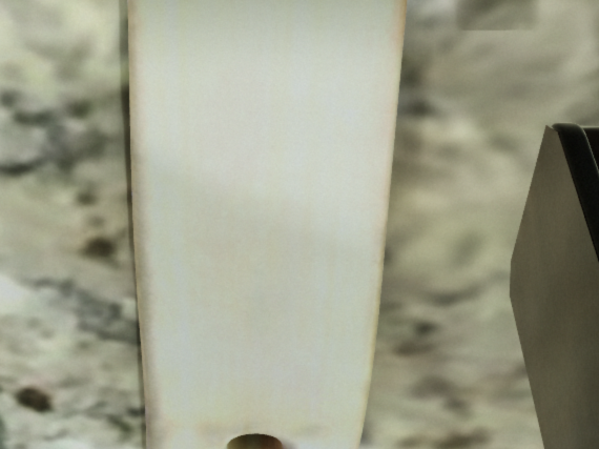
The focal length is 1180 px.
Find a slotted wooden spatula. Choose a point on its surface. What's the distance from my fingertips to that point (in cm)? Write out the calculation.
Where the fingertips would meet: pixel (214, 175), depth ≈ 10.4 cm
Slotted wooden spatula: pixel (269, 197), depth ≈ 11.9 cm
Ahead = object depth − fingertip depth = 11.9 − 10.4 = 1.5 cm
Right of the fingertips ≈ 0.6 cm
Down from the fingertips ≈ 0.3 cm
Straight-line distance = √(ahead² + right² + down²) = √(1.5² + 0.6² + 0.3²) = 1.6 cm
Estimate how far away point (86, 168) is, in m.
0.128
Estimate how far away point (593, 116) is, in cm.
12.3
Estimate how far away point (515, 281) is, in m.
0.106
